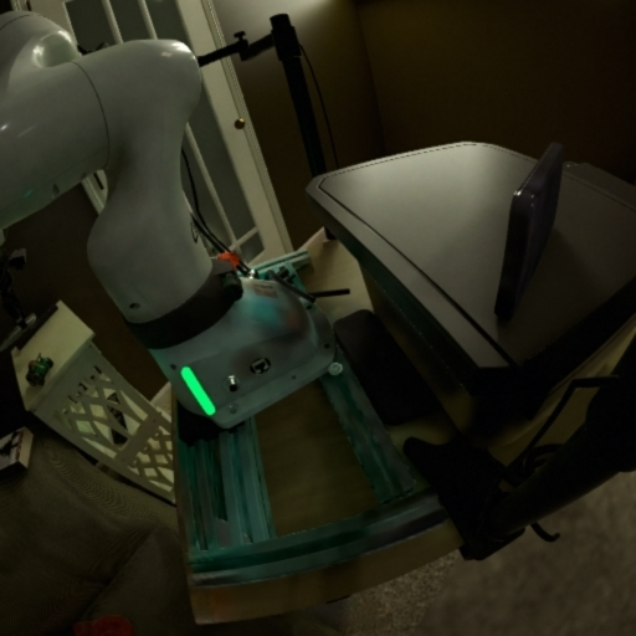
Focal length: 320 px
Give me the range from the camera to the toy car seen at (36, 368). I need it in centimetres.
51.2 cm
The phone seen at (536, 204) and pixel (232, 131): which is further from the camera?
pixel (232, 131)
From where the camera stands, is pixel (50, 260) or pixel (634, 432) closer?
pixel (634, 432)
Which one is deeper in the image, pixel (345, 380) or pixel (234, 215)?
pixel (234, 215)
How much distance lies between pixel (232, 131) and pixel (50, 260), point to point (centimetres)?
100.2 cm
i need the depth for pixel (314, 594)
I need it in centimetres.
22.4 cm
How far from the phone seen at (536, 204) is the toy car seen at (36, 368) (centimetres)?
85.8 cm
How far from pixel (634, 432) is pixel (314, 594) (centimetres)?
30.1 cm
